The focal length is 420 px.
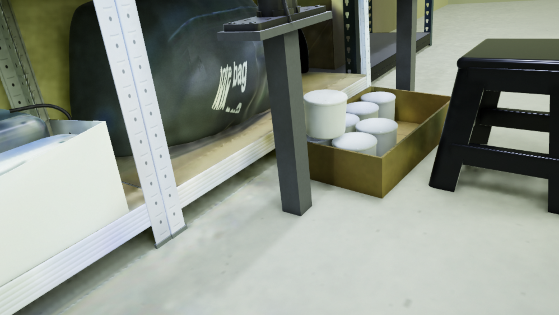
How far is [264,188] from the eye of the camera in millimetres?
898

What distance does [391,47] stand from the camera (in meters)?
1.839

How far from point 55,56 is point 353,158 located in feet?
2.330

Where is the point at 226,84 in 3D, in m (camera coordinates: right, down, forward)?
(-0.114, -0.156, 0.887)

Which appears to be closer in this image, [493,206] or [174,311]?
[174,311]

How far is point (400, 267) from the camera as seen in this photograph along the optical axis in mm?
626

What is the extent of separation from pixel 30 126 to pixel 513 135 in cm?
102.0

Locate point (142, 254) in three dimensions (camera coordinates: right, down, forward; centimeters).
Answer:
(-23.8, 16.9, 72.2)

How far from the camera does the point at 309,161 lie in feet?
2.937

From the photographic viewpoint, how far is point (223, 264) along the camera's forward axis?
2.212 feet

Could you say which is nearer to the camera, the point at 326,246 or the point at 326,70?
the point at 326,246

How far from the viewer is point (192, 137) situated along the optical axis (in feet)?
3.097

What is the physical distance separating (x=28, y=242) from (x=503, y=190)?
0.798m

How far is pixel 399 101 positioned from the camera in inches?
45.26

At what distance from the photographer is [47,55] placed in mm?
936

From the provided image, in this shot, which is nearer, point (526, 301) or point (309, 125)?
point (526, 301)

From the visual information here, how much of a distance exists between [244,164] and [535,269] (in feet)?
1.827

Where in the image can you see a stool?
[539,77]

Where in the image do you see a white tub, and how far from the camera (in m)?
(321, 128), 0.863 m
